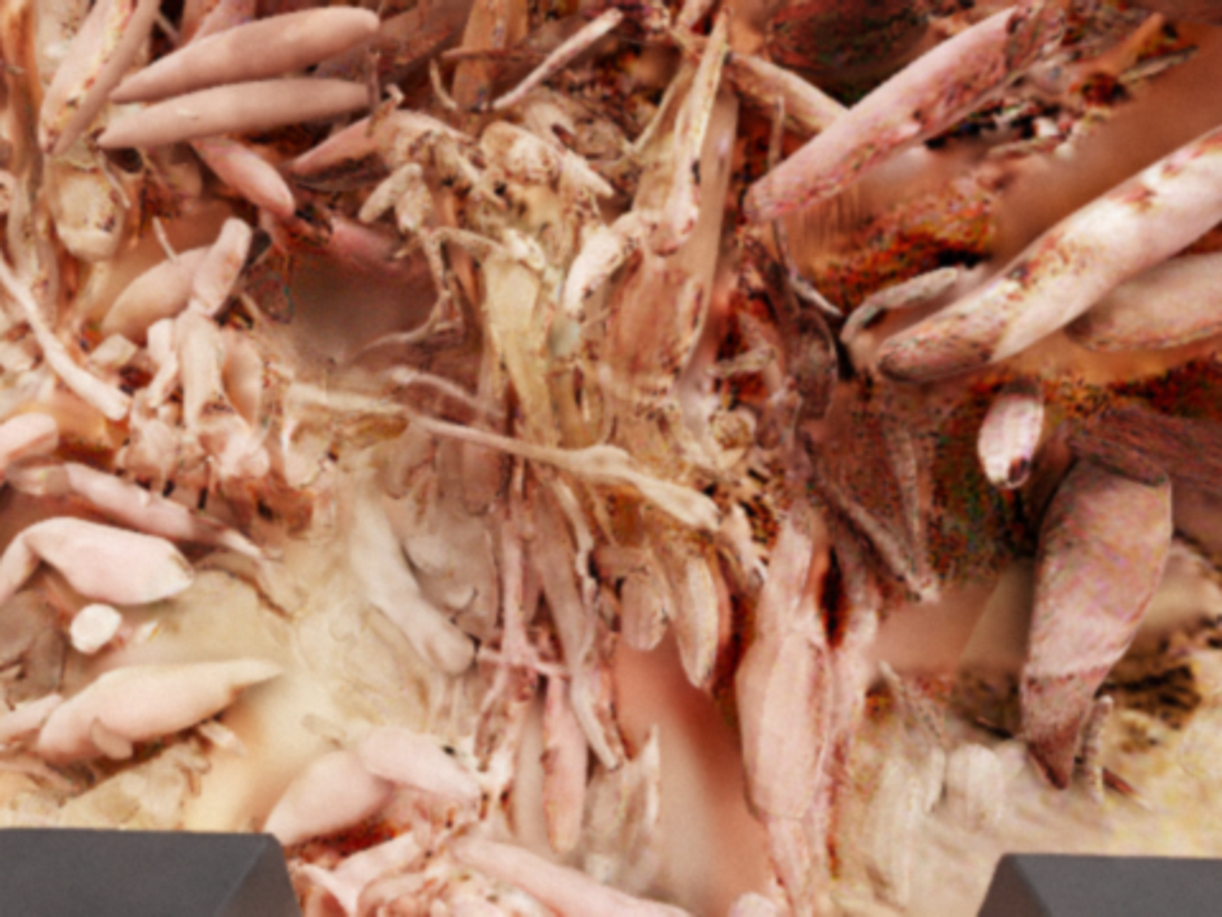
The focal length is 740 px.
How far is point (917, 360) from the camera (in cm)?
17.1
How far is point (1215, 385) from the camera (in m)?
0.205
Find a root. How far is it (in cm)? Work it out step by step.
Position in the image: (556, 778)
Edge pixels: (561, 680), (561, 853)
Size in pixels = 853 - 680 = 173 px
True size ≈ 5.0 cm
Distance = focal length · true size / size in pixels = 740 · 5.0 / 173 = 21.4 cm
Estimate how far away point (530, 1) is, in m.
0.215
